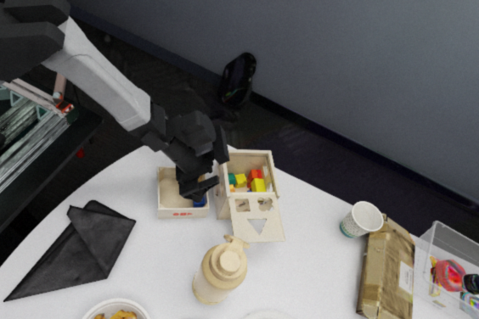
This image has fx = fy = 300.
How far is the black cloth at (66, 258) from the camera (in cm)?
74.2
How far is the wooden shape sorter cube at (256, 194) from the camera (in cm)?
84.1
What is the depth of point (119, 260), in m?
0.746
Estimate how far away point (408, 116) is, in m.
1.750
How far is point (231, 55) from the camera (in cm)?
190.9
